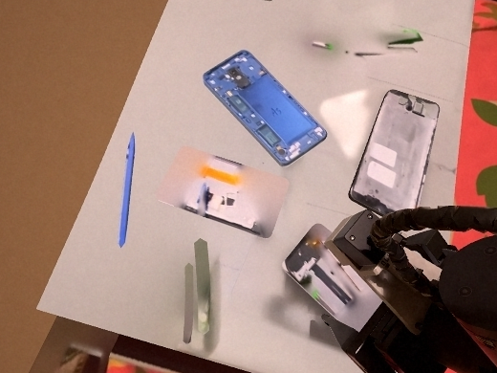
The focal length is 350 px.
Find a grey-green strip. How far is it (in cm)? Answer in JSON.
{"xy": [201, 274], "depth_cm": 39.3}
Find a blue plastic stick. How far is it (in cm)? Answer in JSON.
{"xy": [127, 183], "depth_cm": 44.2}
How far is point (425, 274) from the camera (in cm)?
26.3
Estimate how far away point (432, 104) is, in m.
0.450
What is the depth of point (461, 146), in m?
0.639
